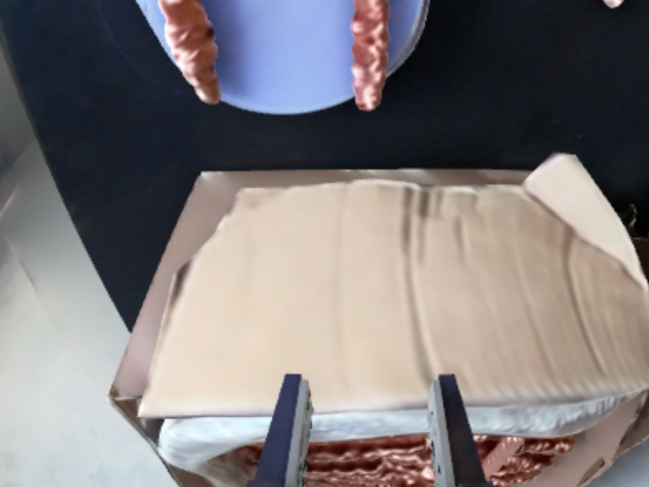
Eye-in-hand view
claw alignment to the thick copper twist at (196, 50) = left: 80 mm / up: 81 mm
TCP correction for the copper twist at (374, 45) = right: 2 mm / up: 80 mm
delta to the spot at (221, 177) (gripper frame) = left: 100 mm / down: 13 mm / forward: 209 mm
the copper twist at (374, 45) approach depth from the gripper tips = 131 mm
